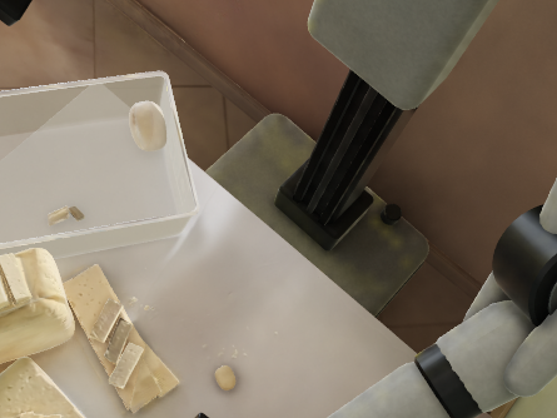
[request] Camera distance of the point at x=208, y=137? Give it in meters. Roughly is fine. Leave out the unit.
[reply] 1.9
[request] Quick one: depth of the translucent plastic bin at x=153, y=195? Give it in meters. Roughly is fine. Leave out the unit.
[reply] 1.0
[request] Between the point at x=182, y=100 and the point at x=454, y=401, which is nearer the lens?
[reply] point at x=454, y=401
[request] what depth is the point at x=108, y=4 at
Give it in meters. Roughly is fine. Leave out the unit.
[reply] 2.0
[request] Work out how far the point at x=537, y=105 is from the camera's viewpoint. Give it in meters. Roughly is fine. Leave out the unit.
[reply] 1.3
[request] What's the range from the camera to the point at x=288, y=23? Give it in meters. Roughly is fine. Leave out the unit.
[reply] 1.6
